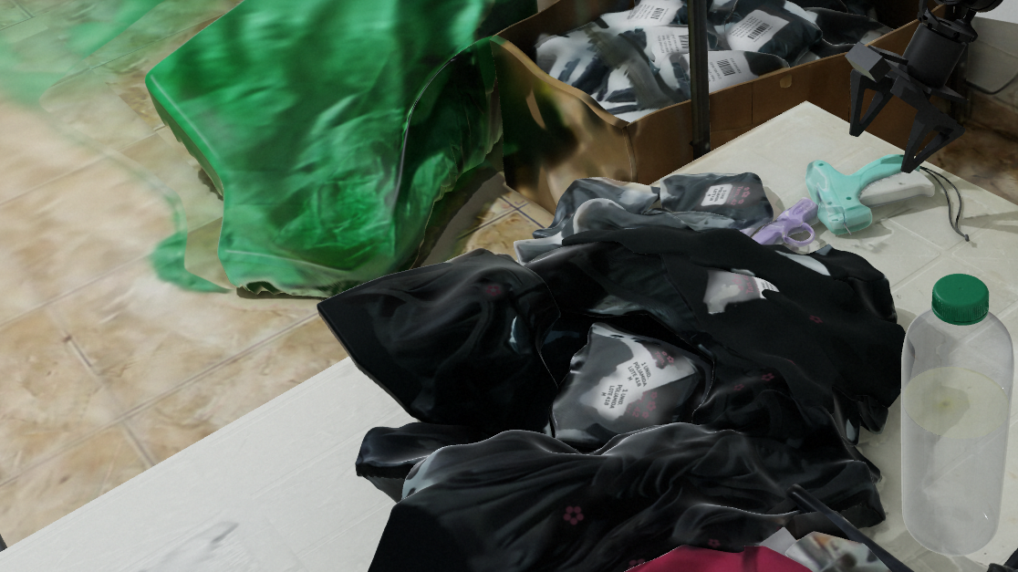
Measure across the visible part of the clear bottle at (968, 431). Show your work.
Actual span ~ 8.5 cm
Endpoints: (901, 431), (1008, 431)
Span in the image = 1008 - 901 = 107 px
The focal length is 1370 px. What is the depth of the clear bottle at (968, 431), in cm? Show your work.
Depth = focal length * actual span / span in the image = 1370 * 8.5 / 107 = 108.8 cm
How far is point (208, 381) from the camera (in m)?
2.694
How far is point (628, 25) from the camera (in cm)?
292.2
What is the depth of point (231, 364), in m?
2.726
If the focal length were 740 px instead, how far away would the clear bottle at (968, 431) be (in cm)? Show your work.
Depth = focal length * actual span / span in the image = 740 * 8.5 / 107 = 58.8 cm
